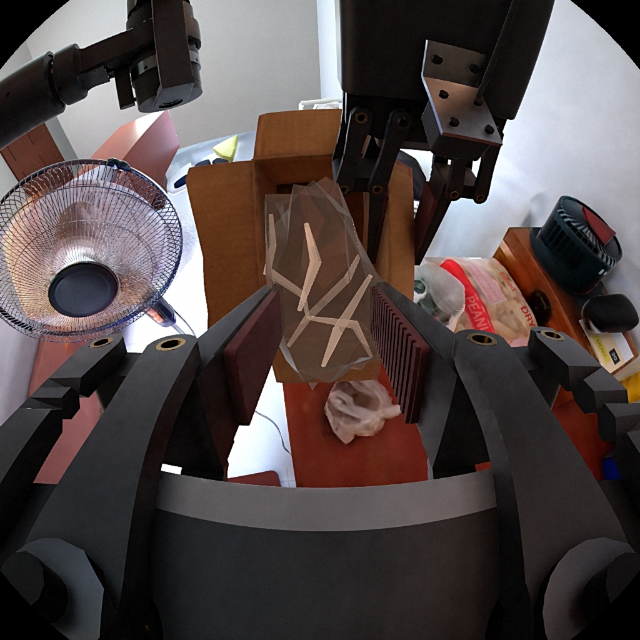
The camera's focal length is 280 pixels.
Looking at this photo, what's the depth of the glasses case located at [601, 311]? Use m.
0.222 metres
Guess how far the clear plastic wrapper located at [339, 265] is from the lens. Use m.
0.107 metres
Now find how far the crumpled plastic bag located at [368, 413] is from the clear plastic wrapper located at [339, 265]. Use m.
0.206 metres
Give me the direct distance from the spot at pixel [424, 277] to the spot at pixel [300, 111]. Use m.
0.241 metres
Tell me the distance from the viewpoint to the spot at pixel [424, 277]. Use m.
0.330 metres
